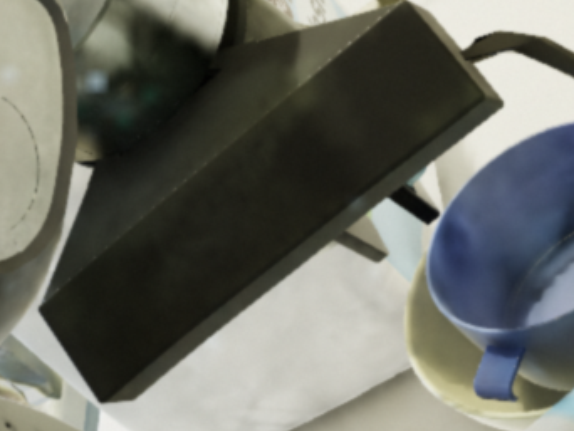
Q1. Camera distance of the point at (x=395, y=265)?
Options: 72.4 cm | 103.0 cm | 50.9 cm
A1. 72.4 cm

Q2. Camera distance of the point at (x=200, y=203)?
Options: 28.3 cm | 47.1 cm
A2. 47.1 cm

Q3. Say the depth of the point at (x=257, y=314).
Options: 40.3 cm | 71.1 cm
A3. 71.1 cm

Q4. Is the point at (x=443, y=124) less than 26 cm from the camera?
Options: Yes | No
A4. No

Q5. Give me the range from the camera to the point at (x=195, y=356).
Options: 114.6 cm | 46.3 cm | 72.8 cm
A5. 72.8 cm

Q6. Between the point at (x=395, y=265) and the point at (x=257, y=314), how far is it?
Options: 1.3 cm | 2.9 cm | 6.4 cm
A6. 6.4 cm

